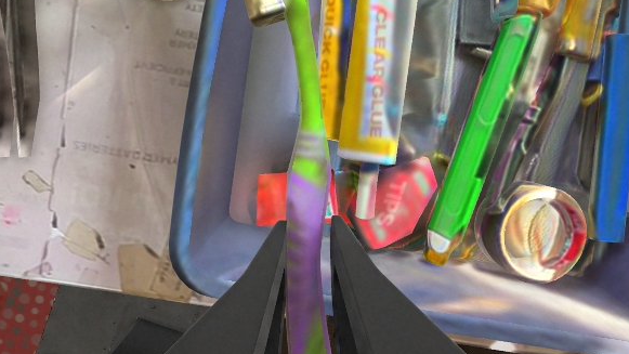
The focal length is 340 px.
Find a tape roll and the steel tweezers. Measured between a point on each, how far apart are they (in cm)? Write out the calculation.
Tape roll: pixel (573, 223), depth: about 19.1 cm
Steel tweezers: pixel (12, 84), depth: about 19.8 cm
Gap across the image: about 33.3 cm
Depth gap = 19.8 - 19.1 = 0.7 cm
Distance = sqrt(gap across the image^2 + depth gap^2) = sqrt(33.3^2 + 0.7^2) = 33.3 cm
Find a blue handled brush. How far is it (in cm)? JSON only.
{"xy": [614, 169], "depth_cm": 18.7}
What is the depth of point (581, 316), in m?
0.17
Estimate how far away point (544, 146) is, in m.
0.20
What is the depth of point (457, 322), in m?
0.15
